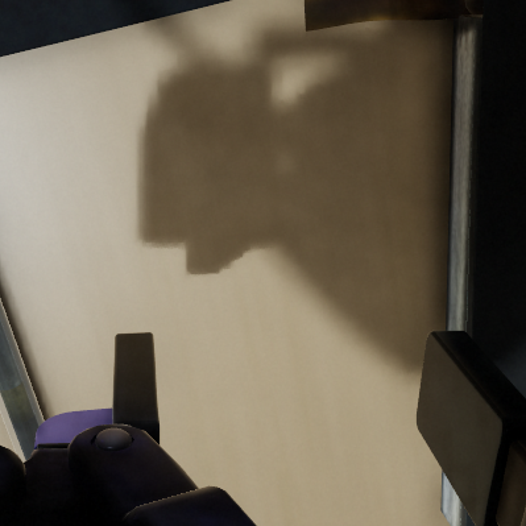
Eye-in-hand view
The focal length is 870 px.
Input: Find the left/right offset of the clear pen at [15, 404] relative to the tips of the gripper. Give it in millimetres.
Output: Maybe 60 mm to the left.
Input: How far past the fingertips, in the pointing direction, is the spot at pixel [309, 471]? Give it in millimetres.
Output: 51 mm forward.
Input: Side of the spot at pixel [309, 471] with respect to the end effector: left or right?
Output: Right, no doubt.
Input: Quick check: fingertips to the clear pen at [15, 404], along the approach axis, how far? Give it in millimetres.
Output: 40 mm more.
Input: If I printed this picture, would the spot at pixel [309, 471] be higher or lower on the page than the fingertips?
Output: The spot at pixel [309, 471] is lower in the picture.
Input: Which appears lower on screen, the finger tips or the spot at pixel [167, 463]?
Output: The spot at pixel [167, 463] is lower in the photo.
